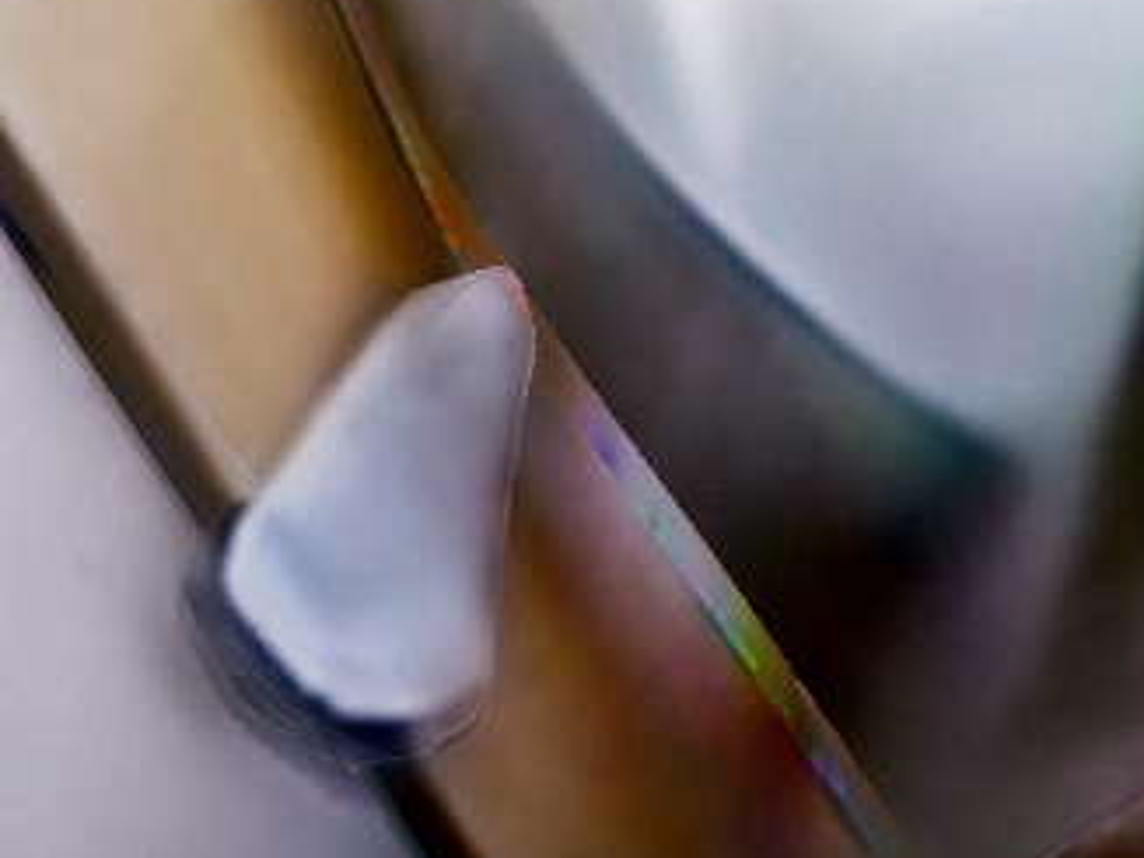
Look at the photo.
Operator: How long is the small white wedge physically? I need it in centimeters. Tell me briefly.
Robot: My estimate is 14.7 cm.
